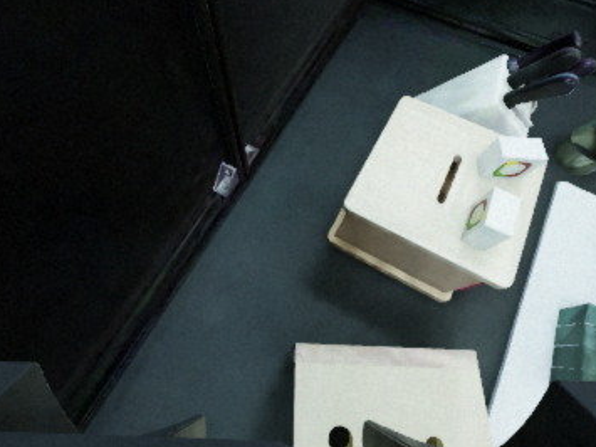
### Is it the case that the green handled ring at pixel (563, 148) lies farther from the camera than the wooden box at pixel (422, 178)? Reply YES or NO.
YES.

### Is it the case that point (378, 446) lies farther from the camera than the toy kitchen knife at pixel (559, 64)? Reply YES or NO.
NO.

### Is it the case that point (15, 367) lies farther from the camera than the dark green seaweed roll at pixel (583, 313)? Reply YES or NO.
NO.

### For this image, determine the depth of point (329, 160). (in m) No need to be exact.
0.44

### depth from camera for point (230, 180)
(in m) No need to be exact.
0.38

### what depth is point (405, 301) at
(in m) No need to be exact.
0.38

